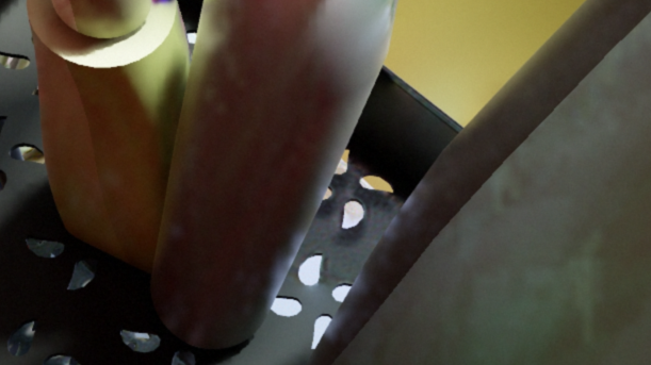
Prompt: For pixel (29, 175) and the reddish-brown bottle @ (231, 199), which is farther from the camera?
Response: pixel (29, 175)

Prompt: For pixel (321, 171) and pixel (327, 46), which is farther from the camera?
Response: pixel (321, 171)

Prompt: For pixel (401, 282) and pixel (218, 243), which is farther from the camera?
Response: pixel (218, 243)

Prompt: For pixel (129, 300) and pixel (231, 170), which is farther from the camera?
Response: pixel (129, 300)

